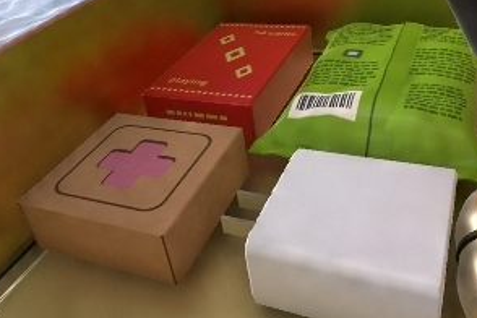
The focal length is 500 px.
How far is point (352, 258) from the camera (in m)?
0.124
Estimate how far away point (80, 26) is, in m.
0.198
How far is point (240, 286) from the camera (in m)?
0.155
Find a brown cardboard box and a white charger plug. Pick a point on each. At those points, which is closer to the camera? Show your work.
Brown cardboard box: at (189, 172), depth ~ 17.1 cm
White charger plug: at (369, 255), depth ~ 12.5 cm
Comparison: 12.5 < 17.1
Closer to the camera: white charger plug
